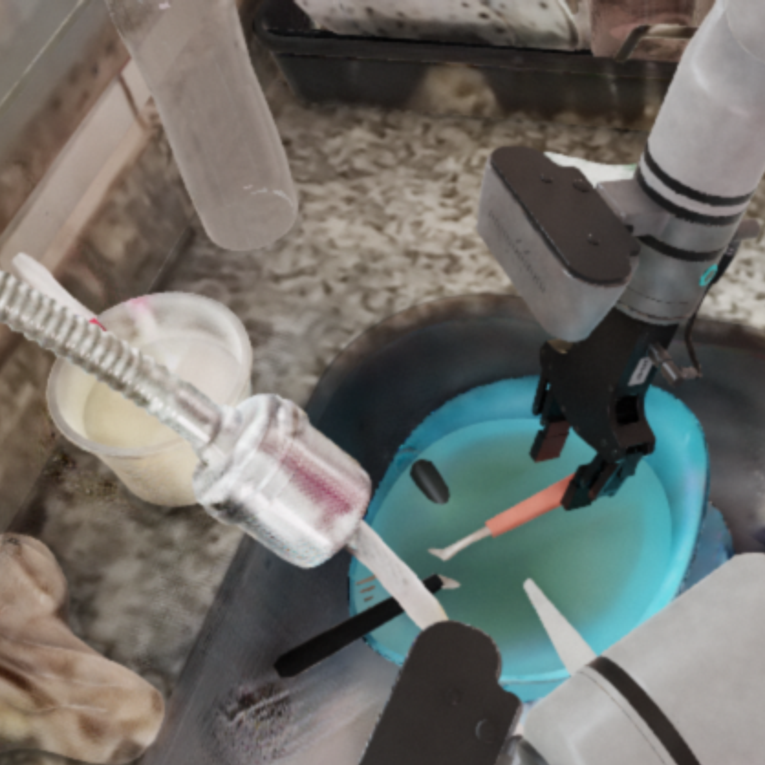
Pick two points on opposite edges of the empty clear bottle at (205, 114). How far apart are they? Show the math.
True size ≈ 6.0 cm
Opposite edges: (166, 131), (261, 90)
Size in the image = sqrt((261 - 166)^2 + (131 - 90)^2) = 103 px
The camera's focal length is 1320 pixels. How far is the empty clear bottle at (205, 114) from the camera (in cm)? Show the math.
Distance = focal length * true size / size in the image = 1320 * 6.0 / 103 = 76.9 cm
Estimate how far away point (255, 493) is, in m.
0.425
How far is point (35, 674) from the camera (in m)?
0.623
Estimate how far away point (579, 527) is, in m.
0.789
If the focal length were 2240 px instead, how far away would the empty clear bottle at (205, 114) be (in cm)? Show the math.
Distance = focal length * true size / size in the image = 2240 * 6.0 / 103 = 130.5 cm
